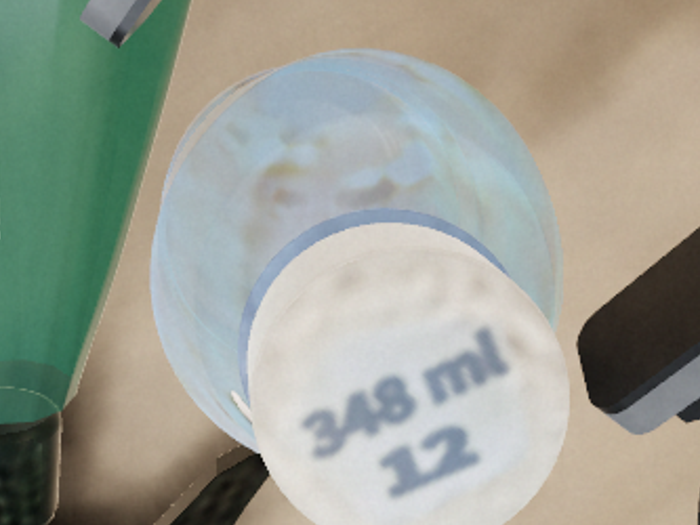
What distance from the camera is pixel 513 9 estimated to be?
0.22 m

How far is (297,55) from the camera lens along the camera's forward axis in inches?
8.33

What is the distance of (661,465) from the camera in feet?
0.82

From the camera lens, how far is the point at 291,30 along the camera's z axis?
210 mm

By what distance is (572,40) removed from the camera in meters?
0.22

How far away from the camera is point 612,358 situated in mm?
151

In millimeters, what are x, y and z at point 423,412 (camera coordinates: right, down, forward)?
(6, 14, 95)

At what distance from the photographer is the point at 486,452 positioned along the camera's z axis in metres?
0.10

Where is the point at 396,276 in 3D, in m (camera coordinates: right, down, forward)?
(0.004, 0.001, 0.091)

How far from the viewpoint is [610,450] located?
0.25m

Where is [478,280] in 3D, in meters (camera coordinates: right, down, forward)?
(0.012, 0.001, 0.092)

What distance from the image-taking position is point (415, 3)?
0.697ft
